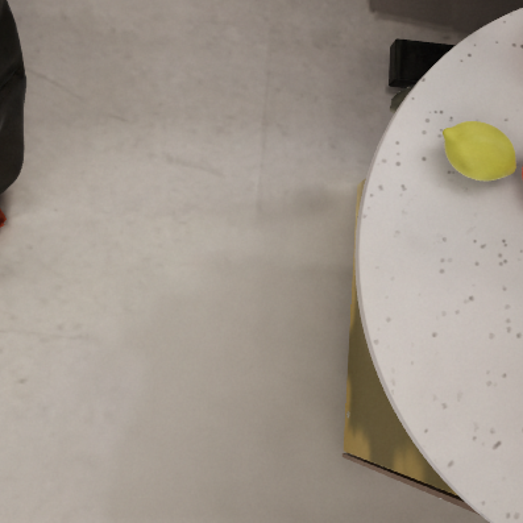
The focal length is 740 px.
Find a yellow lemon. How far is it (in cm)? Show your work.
Position in the image: (476, 156)
Edges: (445, 150), (515, 150)
Apparent size = 515 − 445 = 70 px
Physical size ≈ 4.6 cm
Distance = focal length × physical size ÷ apparent size = 740 × 4.6 ÷ 70 = 48.6 cm
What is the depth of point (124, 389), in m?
1.046
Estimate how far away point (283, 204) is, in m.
1.106
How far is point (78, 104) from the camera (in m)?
1.115
